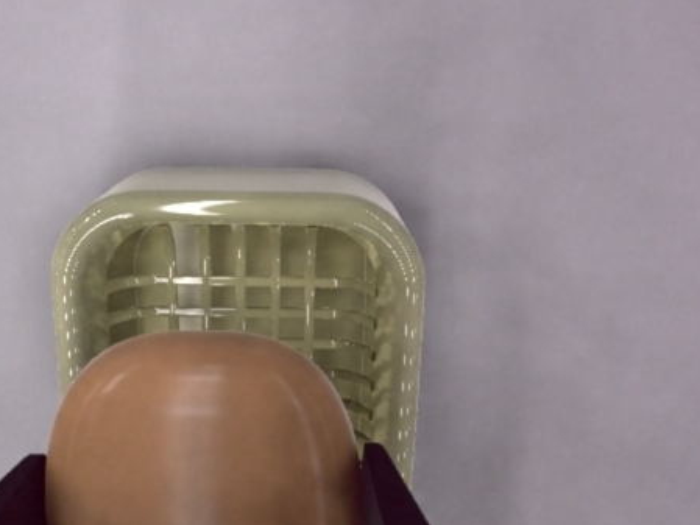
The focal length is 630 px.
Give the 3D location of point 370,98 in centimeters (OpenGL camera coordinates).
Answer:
(0.5, 4.2, -16.2)

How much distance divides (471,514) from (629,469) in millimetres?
50

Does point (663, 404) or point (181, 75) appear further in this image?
point (663, 404)

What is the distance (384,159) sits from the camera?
16.7 cm

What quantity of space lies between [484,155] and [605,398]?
0.272 feet

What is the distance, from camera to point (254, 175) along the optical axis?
15.3 centimetres

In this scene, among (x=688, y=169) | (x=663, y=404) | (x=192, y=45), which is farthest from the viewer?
(x=663, y=404)

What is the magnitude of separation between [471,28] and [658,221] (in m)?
0.074

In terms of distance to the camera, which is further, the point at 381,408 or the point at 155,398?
the point at 381,408

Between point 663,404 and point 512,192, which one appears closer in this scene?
point 512,192

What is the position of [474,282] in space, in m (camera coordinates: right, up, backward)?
(0.034, -0.006, -0.179)

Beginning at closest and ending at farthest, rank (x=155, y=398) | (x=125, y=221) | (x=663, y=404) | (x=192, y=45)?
(x=155, y=398) → (x=125, y=221) → (x=192, y=45) → (x=663, y=404)

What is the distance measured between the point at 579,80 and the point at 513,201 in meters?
0.034

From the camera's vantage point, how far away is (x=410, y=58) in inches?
6.29

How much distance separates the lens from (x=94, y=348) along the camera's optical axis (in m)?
0.145

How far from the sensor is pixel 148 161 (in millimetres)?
161

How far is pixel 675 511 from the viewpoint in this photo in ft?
0.677

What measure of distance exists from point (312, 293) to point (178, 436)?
0.215 feet

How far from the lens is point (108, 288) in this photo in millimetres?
147

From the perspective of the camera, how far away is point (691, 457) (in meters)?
0.201

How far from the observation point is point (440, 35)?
159 millimetres

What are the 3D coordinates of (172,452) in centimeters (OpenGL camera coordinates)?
(-2.9, -3.1, -9.9)

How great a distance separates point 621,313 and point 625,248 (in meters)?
0.019
